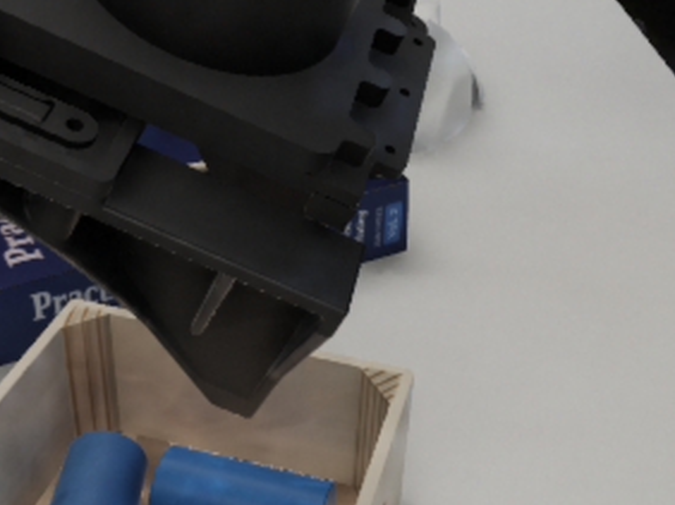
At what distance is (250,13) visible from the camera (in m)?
0.18

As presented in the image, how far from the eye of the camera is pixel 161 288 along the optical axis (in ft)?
0.76

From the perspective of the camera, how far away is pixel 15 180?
0.19 meters

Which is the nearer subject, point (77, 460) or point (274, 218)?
point (274, 218)

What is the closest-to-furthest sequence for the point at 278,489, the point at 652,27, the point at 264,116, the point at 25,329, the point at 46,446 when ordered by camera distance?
the point at 264,116 → the point at 278,489 → the point at 46,446 → the point at 25,329 → the point at 652,27

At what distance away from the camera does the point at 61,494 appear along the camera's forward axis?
1.110ft

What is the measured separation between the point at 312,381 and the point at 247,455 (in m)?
0.05

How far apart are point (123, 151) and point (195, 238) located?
2.1 centimetres

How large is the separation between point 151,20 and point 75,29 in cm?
1.4

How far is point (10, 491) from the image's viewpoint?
34.8 centimetres

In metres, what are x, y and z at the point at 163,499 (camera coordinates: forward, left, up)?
(0.344, 0.059, -0.084)

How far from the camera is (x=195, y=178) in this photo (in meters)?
0.20

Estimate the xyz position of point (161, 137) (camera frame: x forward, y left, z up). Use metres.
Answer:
(0.526, 0.091, 0.059)

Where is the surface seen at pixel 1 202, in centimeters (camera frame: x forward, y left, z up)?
(20.1, 6.7, 1.0)

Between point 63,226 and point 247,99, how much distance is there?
4.9 cm

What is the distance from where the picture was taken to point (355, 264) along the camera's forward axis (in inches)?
8.13

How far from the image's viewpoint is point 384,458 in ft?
1.03

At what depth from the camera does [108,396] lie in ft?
1.28

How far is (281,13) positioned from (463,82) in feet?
1.56

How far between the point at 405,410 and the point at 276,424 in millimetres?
58

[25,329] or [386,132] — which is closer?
[386,132]

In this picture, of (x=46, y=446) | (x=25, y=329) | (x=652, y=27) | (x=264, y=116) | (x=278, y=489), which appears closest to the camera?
(x=264, y=116)

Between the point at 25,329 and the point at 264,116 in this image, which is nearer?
the point at 264,116
